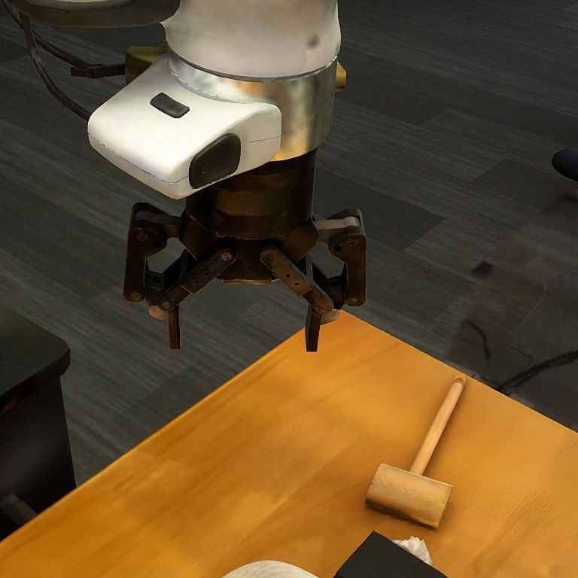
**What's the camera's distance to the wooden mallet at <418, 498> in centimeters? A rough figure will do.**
Approximately 70 cm.

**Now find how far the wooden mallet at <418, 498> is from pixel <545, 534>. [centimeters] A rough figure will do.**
Approximately 11 cm.

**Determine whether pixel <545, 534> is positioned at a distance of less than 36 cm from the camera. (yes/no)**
No.

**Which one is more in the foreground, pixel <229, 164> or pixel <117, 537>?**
Pixel <229, 164>.

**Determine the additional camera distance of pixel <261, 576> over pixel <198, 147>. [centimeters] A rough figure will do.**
Approximately 20 cm.

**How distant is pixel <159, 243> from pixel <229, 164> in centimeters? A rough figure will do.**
Approximately 11 cm.

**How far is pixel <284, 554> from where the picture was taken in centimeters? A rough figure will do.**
Approximately 68 cm.

